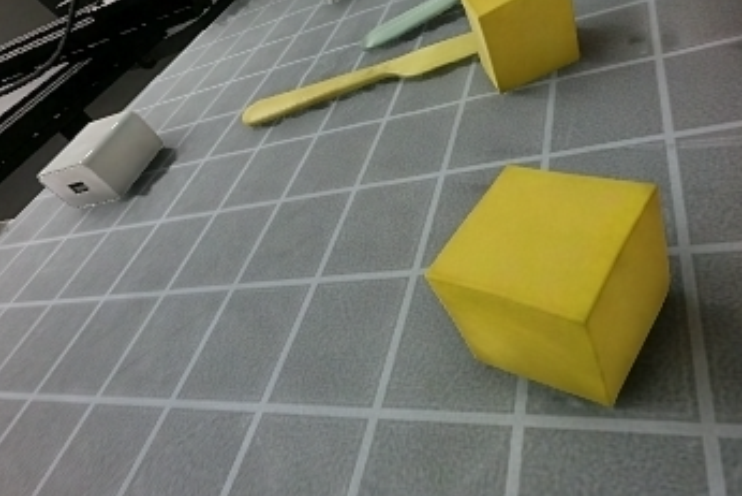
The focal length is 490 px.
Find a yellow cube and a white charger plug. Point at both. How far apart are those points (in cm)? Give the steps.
Yellow cube: pixel (520, 44), depth: about 19.1 cm
White charger plug: pixel (84, 179), depth: about 27.3 cm
Offset in the image plane: about 23.0 cm
Depth offset = 27.3 - 19.1 = 8.2 cm
Straight-line distance = sqrt(offset in the image plane^2 + depth offset^2) = sqrt(23.0^2 + 8.2^2) = 24.4 cm
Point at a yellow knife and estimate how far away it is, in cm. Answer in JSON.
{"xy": [312, 93], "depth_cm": 26.4}
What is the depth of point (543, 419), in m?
0.112
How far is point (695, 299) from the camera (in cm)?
11.7
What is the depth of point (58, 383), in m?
0.192
